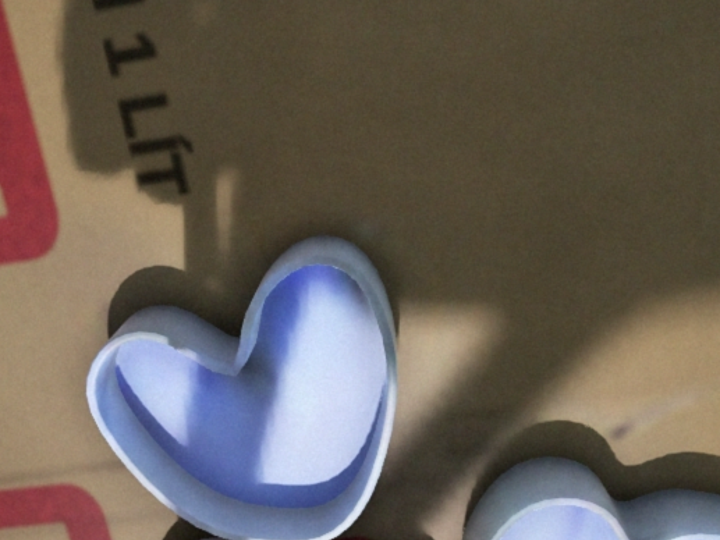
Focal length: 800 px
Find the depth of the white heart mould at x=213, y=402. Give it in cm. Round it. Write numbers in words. twenty-one centimetres
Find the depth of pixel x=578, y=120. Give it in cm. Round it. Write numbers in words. nineteen centimetres
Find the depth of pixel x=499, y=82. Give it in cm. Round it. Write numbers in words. nineteen centimetres
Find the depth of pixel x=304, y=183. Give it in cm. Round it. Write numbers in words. twenty centimetres
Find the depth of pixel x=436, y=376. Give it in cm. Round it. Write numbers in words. twenty-one centimetres
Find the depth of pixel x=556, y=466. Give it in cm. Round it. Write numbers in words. twenty-one centimetres
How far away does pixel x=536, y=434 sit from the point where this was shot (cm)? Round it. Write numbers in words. twenty-one centimetres
